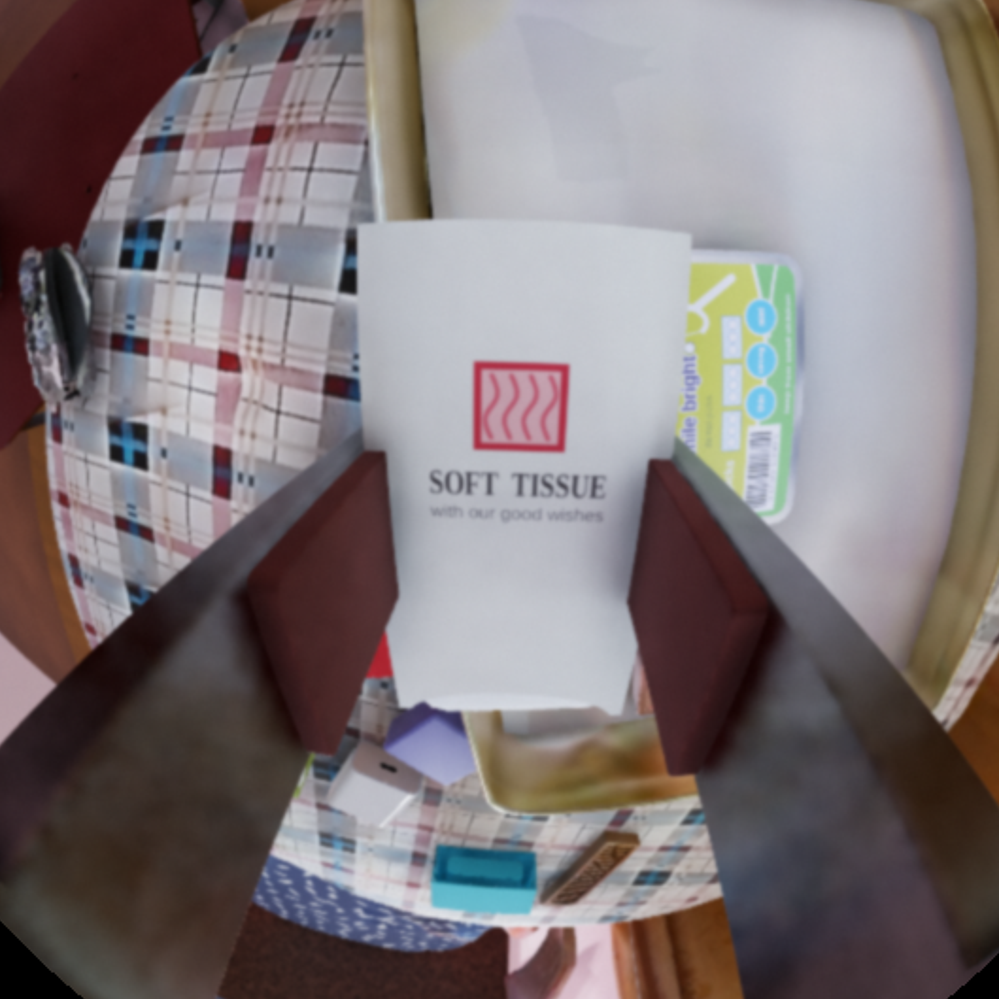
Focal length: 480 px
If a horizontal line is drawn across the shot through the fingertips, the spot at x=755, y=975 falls below it.
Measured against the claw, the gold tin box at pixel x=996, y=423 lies right.
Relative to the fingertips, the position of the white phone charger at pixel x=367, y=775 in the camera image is lower.
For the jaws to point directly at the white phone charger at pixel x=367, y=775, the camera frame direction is down.
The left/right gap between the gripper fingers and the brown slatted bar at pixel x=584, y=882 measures 4.4 centimetres right.
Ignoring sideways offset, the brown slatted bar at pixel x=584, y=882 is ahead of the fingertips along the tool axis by 5.4 centimetres.
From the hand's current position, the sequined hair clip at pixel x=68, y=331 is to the left.
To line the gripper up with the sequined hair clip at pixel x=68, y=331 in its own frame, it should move 18.6 centimetres left and 3.6 centimetres up.
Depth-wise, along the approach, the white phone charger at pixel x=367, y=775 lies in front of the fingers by 5.3 centimetres.
